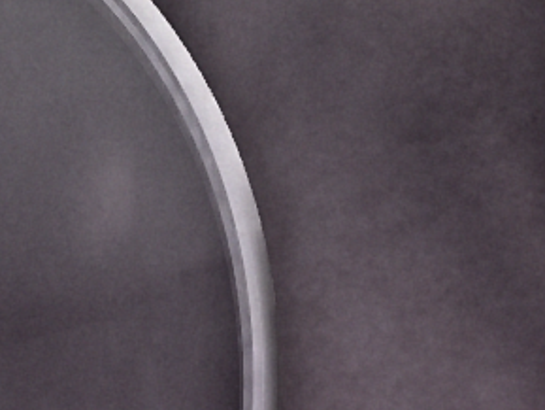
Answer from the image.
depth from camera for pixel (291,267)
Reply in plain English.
Pixel (291,267) is at a depth of 0.227 metres.
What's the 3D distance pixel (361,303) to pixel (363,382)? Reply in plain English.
The distance from pixel (361,303) to pixel (363,382) is 0.014 metres.
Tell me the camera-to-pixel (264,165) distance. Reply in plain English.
Relative to the camera, pixel (264,165) sits at a depth of 0.233 metres.
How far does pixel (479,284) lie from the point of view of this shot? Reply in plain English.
Relative to the camera, pixel (479,284) sits at a depth of 0.228 metres.
